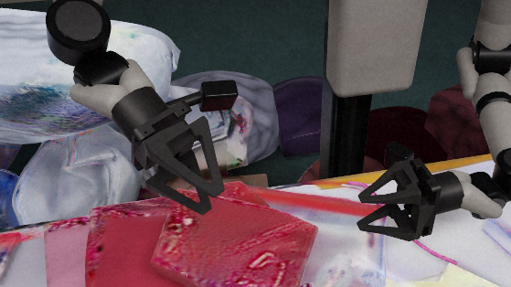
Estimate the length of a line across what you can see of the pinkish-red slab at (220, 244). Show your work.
Actual span ≈ 20.2 cm
Edge pixels: (162, 226), (305, 271)
Span in the image = √((305 − 162)² + (271 − 226)²) = 150 px
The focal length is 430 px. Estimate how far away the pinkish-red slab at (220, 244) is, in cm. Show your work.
Distance from the camera = focal length × actual span ÷ span in the image = 430 × 20.2 ÷ 150 = 57.9 cm
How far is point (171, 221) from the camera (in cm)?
59.6
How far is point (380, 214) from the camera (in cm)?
64.2
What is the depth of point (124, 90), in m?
0.47
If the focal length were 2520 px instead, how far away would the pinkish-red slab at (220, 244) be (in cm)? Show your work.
Distance from the camera = focal length × actual span ÷ span in the image = 2520 × 20.2 ÷ 150 = 339.4 cm
